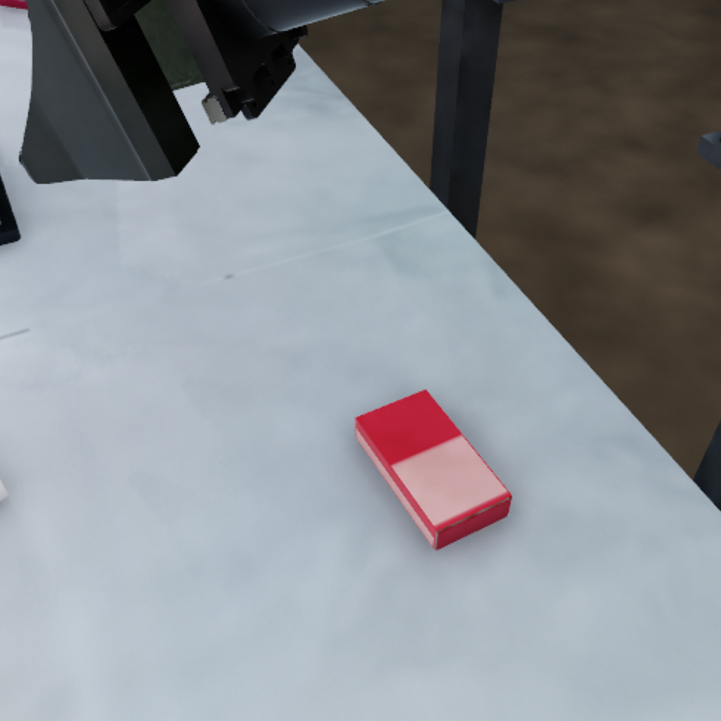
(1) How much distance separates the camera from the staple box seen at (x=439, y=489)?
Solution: 34 cm
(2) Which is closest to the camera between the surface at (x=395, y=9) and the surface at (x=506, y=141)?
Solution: the surface at (x=506, y=141)
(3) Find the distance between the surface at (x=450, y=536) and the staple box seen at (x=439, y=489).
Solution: 2 cm
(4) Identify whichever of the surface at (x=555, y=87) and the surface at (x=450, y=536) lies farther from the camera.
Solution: the surface at (x=555, y=87)
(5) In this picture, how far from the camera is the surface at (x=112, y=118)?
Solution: 30 cm
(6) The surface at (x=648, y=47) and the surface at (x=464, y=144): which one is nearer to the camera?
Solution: the surface at (x=464, y=144)
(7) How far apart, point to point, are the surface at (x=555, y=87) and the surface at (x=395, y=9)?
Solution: 52 cm
